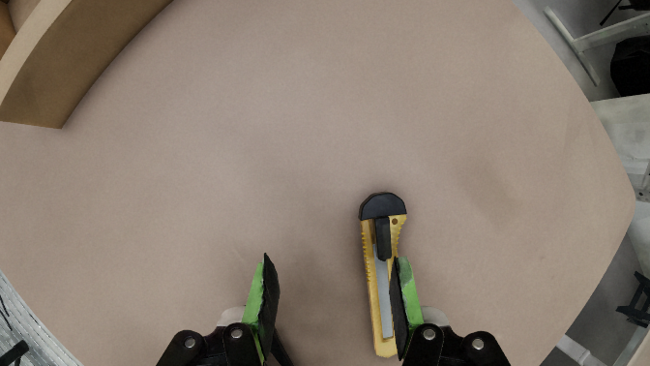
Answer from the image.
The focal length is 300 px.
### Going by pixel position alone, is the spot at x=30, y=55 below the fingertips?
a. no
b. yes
a.

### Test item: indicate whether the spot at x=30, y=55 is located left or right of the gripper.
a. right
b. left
b.

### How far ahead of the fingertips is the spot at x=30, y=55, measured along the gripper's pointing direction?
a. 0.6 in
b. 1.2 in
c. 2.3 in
b.

